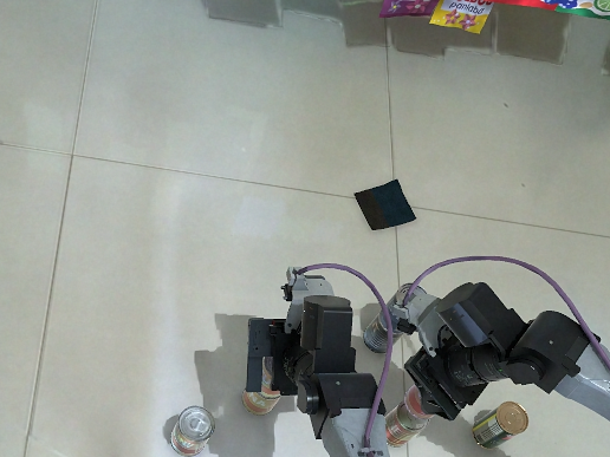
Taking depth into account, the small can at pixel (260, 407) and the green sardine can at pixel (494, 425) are 1.2 feet apart.
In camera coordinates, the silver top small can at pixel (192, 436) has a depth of 4.0 feet.
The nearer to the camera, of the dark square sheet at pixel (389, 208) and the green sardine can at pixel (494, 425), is the green sardine can.
